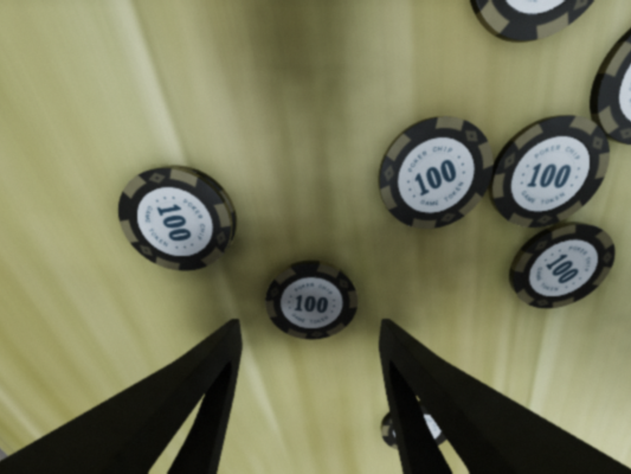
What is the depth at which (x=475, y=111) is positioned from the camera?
0.323ft

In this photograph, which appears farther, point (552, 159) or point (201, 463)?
point (552, 159)

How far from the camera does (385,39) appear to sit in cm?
9.0

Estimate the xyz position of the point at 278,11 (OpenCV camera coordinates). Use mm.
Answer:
(-11, -67, 87)

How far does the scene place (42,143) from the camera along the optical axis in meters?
0.101

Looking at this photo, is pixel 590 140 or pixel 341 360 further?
pixel 341 360

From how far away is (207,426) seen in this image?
0.283 feet

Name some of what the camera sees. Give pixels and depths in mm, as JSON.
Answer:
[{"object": "black chip", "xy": [295, 302], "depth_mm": 126}]

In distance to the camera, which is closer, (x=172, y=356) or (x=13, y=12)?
(x=13, y=12)

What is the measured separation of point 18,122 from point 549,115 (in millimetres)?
180

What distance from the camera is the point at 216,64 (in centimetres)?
9.2

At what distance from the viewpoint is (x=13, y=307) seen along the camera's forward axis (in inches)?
5.07

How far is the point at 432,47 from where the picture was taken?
9.1 centimetres

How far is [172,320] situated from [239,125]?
0.092 meters

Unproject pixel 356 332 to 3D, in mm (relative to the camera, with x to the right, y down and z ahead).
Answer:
(20, 45, 137)

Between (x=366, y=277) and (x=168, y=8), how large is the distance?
0.374ft

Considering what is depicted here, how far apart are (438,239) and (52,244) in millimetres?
155

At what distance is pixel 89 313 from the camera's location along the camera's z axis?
5.15 inches
